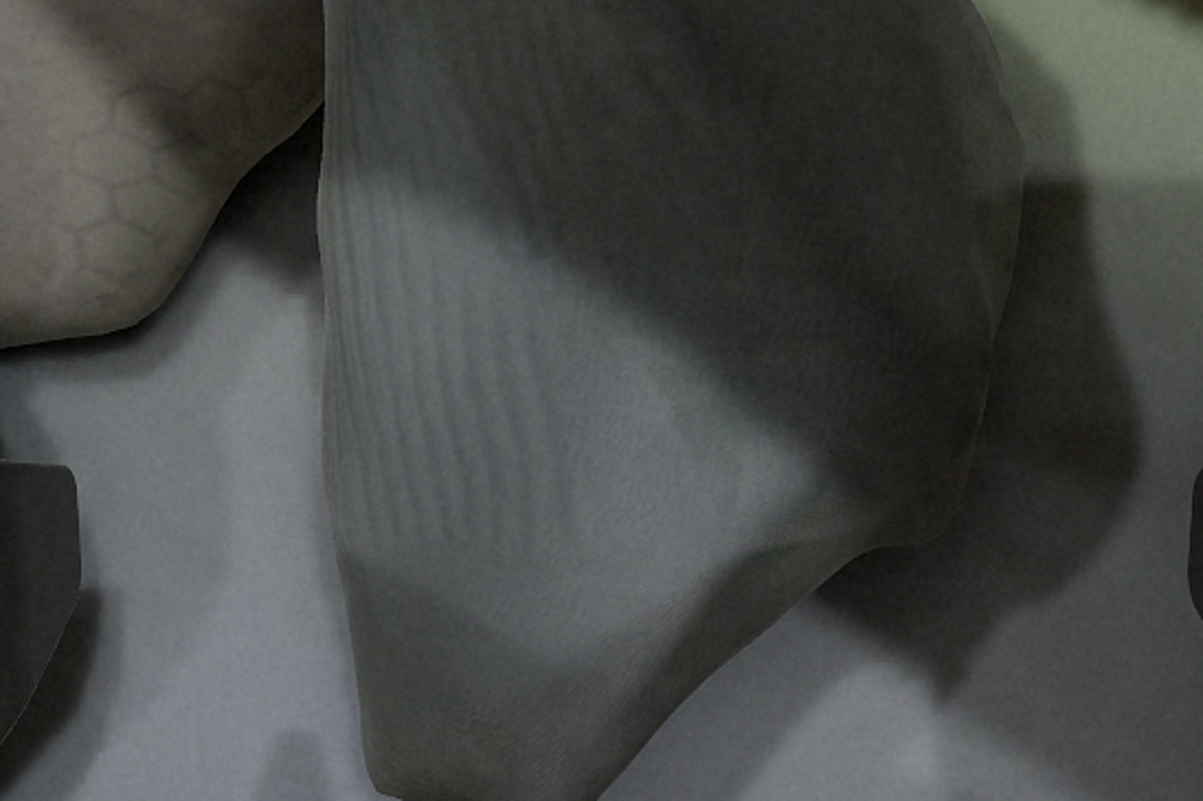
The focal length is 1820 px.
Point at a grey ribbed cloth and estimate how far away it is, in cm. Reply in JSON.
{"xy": [696, 385], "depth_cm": 15.4}
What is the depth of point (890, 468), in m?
0.16
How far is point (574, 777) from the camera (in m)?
0.16
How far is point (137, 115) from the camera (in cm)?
19.3
